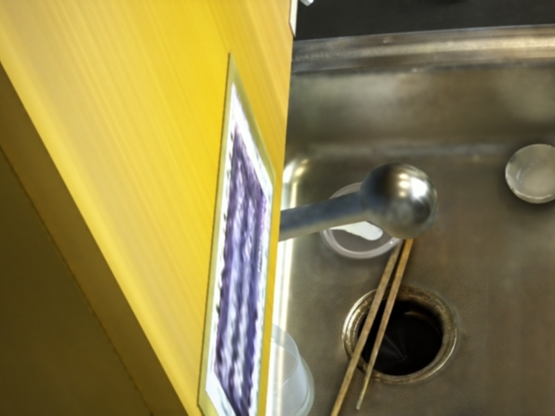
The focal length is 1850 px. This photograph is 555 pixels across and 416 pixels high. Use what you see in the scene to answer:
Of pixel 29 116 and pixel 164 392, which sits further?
pixel 164 392

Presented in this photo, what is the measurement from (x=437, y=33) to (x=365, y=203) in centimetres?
35.8

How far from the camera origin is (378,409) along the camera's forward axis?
1.794m

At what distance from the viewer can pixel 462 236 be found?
1.884 metres

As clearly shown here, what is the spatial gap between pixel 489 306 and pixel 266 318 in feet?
2.328

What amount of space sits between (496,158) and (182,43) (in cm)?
98.2

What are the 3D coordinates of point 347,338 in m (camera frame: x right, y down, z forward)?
(0.070, 0.130, 1.848)

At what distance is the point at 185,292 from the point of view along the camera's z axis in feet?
3.154

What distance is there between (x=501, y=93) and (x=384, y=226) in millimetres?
357

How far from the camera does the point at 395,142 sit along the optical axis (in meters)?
1.938

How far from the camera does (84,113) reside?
802mm

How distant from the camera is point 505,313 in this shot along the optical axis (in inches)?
71.89

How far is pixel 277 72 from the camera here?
4.051 feet

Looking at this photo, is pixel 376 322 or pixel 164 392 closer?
pixel 164 392

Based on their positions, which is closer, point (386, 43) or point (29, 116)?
point (29, 116)

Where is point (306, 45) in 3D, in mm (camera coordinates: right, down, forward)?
(30, -165, 1878)

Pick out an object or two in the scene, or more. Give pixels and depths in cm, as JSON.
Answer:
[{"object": "sink faucet", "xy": [397, 202], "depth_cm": 153.7}, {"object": "dish", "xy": [546, 176], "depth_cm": 189.3}, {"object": "chopstick", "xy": [343, 392], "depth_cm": 180.5}]

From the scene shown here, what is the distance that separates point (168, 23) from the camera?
955mm
